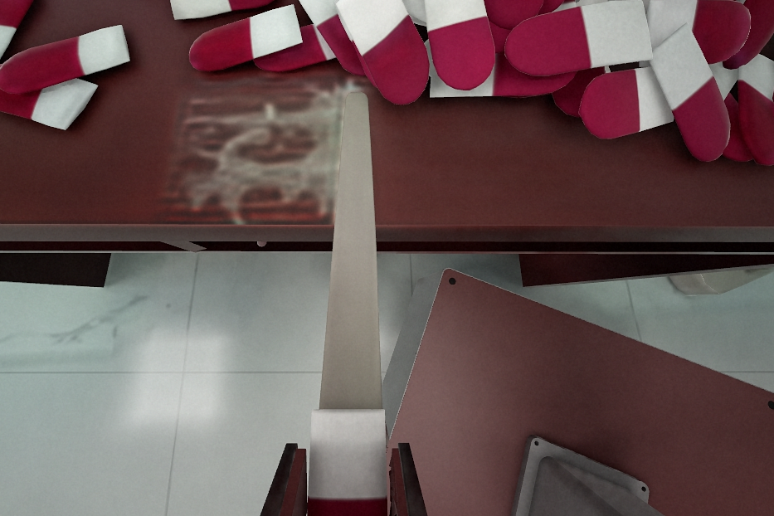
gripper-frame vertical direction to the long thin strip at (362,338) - Up.
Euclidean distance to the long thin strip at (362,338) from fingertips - 4.2cm.
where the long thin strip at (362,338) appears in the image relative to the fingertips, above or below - Above.
